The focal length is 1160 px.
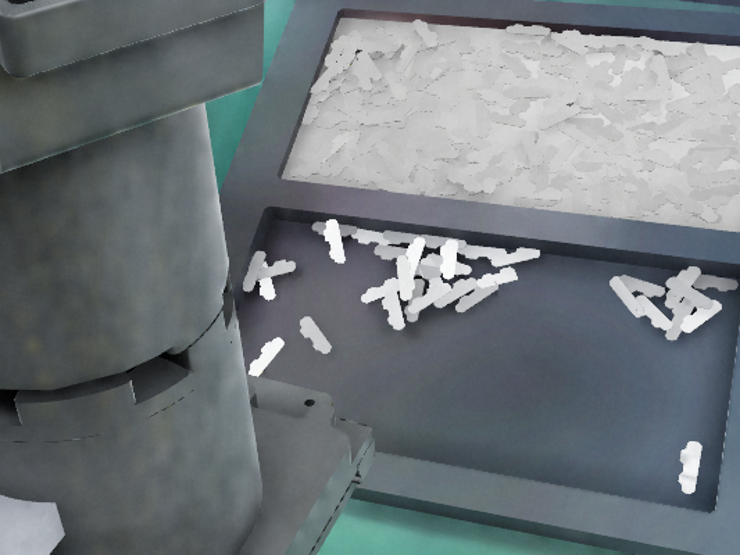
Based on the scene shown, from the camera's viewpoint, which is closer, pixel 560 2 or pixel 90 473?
pixel 90 473

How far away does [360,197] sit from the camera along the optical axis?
405 millimetres

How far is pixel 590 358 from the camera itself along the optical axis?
14.38 inches

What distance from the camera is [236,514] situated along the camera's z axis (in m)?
0.221

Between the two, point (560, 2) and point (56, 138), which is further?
point (560, 2)

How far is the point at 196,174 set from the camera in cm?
18.2

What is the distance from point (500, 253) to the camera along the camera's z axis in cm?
39.0

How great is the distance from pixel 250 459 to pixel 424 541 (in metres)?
0.137

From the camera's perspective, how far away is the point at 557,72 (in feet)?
1.381

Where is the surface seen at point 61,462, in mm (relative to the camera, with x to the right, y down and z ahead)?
(-51, 30, 191)

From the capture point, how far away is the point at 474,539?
34.6cm

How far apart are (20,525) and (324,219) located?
22.8 cm

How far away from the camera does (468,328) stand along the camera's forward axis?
379 millimetres

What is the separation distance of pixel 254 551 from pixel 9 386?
6.6cm

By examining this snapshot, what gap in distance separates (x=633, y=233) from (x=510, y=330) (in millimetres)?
51

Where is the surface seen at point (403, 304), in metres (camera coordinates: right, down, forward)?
(0.011, 0.009, 0.389)

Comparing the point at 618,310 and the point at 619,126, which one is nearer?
the point at 618,310

